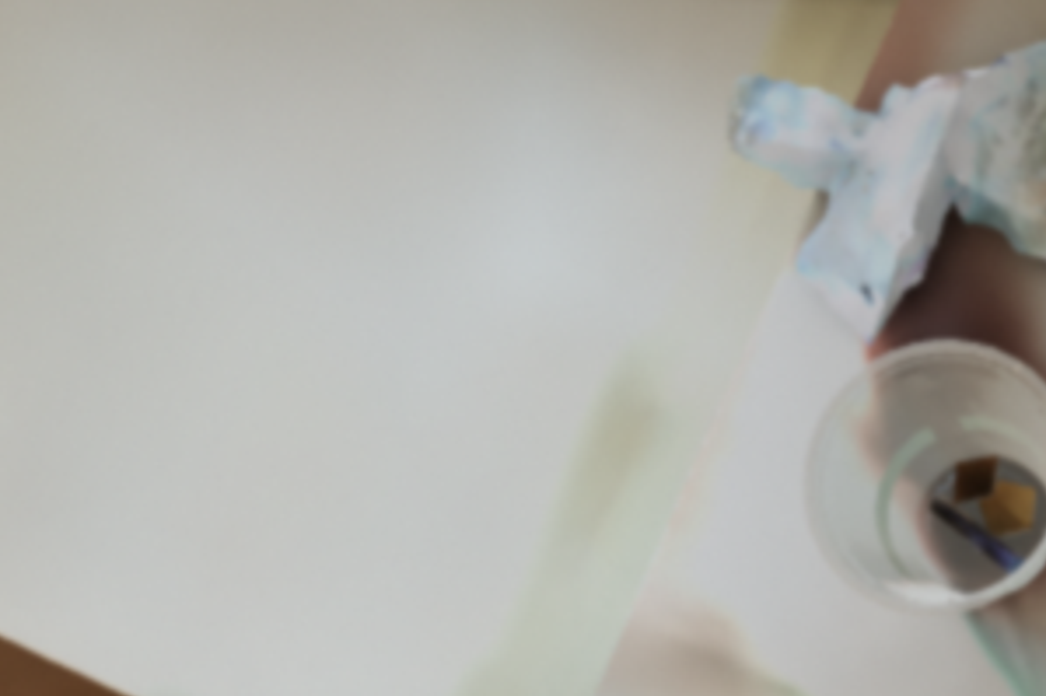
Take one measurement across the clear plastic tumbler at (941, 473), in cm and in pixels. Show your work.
Real size ≈ 9.3 cm
Endpoints: (941, 340), (941, 614)
Size in the image = 614 - 340 = 274 px
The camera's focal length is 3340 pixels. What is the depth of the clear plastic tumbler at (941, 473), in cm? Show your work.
Distance = focal length * real size / size in the image = 3340 * 9.3 / 274 = 113.4 cm
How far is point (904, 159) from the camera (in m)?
1.216
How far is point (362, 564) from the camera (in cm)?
153.9
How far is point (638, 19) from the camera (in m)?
1.524
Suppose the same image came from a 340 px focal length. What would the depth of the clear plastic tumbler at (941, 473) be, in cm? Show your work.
Distance = focal length * real size / size in the image = 340 * 9.3 / 274 = 11.5 cm
